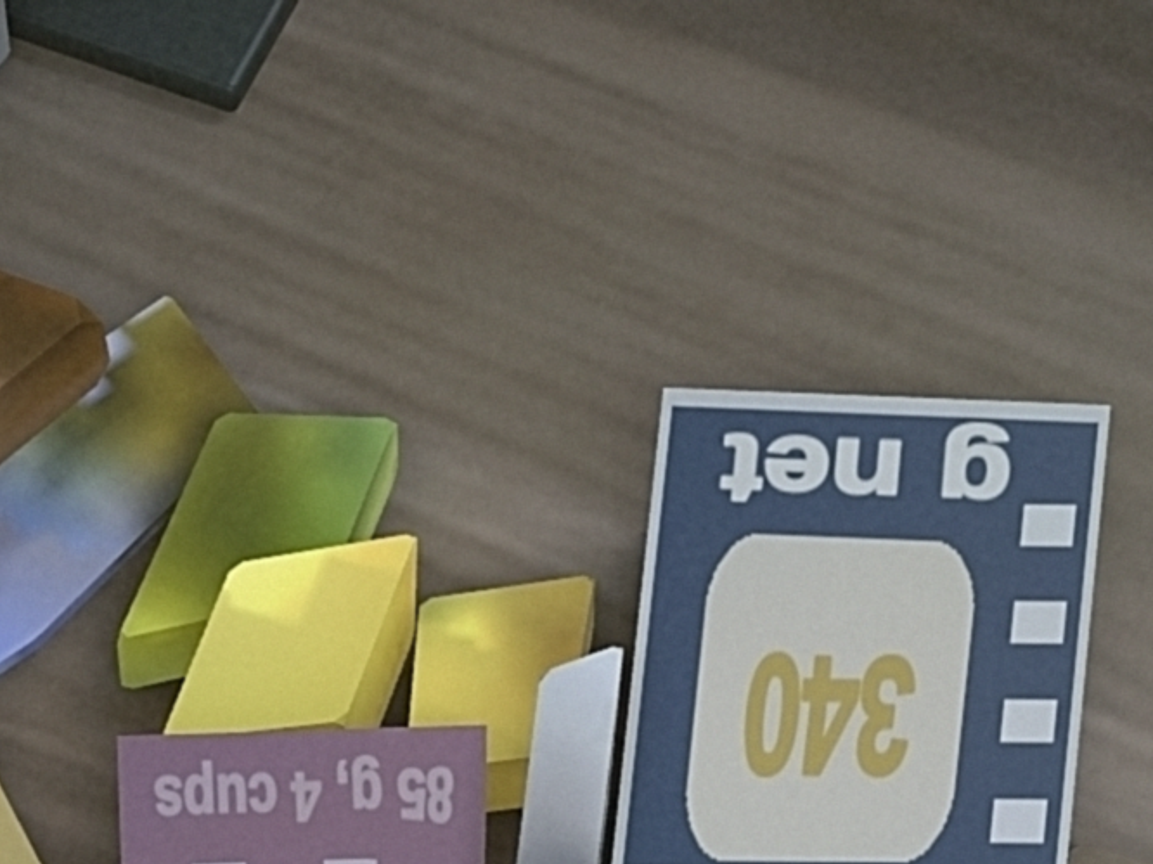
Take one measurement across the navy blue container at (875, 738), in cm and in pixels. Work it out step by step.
True size ≈ 7.8 cm
Opposite edges: (632, 685), (1079, 728)
Apparent size = √((1079 - 632)² + (728 - 685)²) = 449 px
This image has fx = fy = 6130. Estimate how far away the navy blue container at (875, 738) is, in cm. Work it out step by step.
Distance from the camera = focal length × true size / apparent size = 6130 × 7.8 / 449 = 106.5 cm
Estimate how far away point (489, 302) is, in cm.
115.6
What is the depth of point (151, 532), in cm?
112.9
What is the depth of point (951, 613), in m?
1.074
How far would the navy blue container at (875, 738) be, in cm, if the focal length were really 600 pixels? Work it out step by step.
Distance from the camera = focal length × true size / apparent size = 600 × 7.8 / 449 = 10.4 cm
